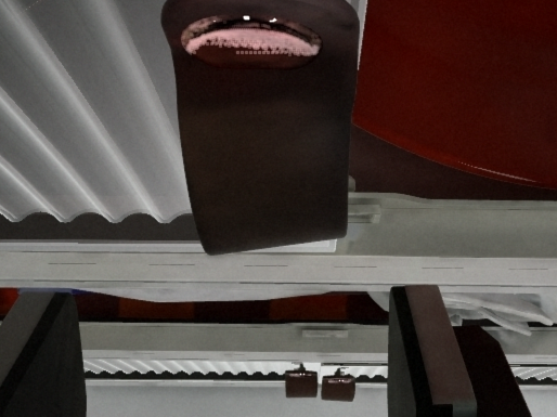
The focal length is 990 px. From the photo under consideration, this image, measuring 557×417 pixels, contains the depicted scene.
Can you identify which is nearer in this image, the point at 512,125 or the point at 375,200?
the point at 375,200

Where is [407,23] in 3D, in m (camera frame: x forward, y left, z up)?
(0.281, -0.037, 0.053)

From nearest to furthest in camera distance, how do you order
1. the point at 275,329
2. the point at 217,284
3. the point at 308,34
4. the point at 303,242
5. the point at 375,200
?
the point at 308,34 < the point at 303,242 < the point at 375,200 < the point at 217,284 < the point at 275,329

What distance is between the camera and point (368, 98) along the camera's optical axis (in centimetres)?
26.2

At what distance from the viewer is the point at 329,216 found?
0.132 m

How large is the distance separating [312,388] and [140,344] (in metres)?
0.170

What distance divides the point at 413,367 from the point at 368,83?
16.3 cm

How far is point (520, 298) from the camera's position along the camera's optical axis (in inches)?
19.37

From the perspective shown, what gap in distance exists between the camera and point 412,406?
107 millimetres

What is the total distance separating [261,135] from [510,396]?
42mm

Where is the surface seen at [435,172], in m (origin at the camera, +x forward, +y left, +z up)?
(0.288, -0.046, 0.010)

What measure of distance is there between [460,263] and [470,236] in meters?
0.011

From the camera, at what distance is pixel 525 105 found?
26.6 centimetres

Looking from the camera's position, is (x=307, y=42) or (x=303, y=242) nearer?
(x=307, y=42)

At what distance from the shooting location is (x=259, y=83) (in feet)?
0.365

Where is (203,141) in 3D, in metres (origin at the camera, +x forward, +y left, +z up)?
(0.119, 0.009, 0.008)

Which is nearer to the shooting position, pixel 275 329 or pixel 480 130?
pixel 480 130

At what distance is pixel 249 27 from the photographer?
98 mm

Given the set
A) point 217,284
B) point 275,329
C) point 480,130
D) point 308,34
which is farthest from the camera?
point 275,329

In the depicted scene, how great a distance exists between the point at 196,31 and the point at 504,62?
0.191 meters

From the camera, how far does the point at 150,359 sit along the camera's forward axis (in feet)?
1.816

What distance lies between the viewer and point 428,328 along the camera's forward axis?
120 mm

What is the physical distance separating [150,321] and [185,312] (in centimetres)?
2.3
